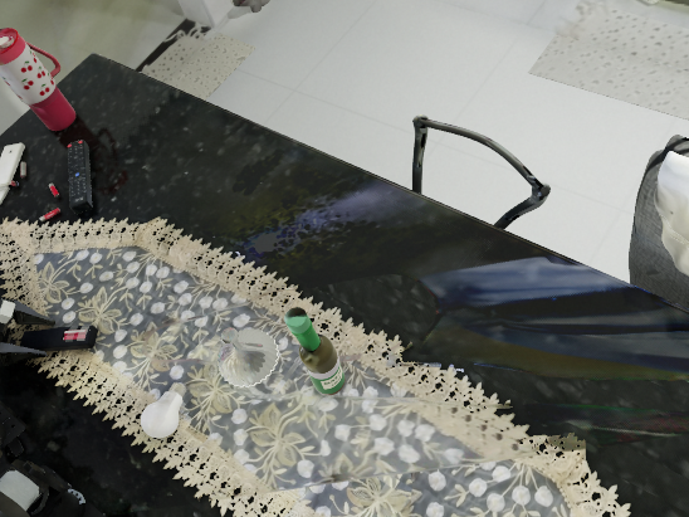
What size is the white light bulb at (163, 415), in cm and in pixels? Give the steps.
Physical size: about 8.5 cm
Opposite edges: (146, 433), (183, 396)
Apparent size = sqrt((183 - 146)^2 + (433 - 396)^2) = 52 px
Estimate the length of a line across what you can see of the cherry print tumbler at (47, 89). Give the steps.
Physical size: about 19.1 cm
Opposite edges: (19, 56), (74, 121)
Apparent size = sqrt((74 - 19)^2 + (121 - 56)^2) = 85 px
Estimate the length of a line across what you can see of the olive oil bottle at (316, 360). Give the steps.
Physical size: about 5.1 cm
Opposite edges: (305, 366), (336, 351)
Apparent size = sqrt((336 - 305)^2 + (366 - 351)^2) = 34 px
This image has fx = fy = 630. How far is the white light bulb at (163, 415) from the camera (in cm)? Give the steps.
Depth = focal length * physical size / apparent size = 630 * 8.5 / 52 = 103.0 cm
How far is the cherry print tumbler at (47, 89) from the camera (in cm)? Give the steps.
Depth = focal length * physical size / apparent size = 630 * 19.1 / 85 = 141.6 cm
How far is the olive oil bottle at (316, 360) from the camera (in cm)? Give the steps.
Depth = focal length * physical size / apparent size = 630 * 5.1 / 34 = 94.5 cm
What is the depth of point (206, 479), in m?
1.01
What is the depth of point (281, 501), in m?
0.97
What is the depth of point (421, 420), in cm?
99.2
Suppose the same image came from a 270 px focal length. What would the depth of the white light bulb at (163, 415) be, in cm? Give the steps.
Depth = focal length * physical size / apparent size = 270 * 8.5 / 52 = 44.1 cm
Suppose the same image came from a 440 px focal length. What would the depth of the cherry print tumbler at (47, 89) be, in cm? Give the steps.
Depth = focal length * physical size / apparent size = 440 * 19.1 / 85 = 98.9 cm
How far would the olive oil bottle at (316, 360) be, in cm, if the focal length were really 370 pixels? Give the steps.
Depth = focal length * physical size / apparent size = 370 * 5.1 / 34 = 55.5 cm
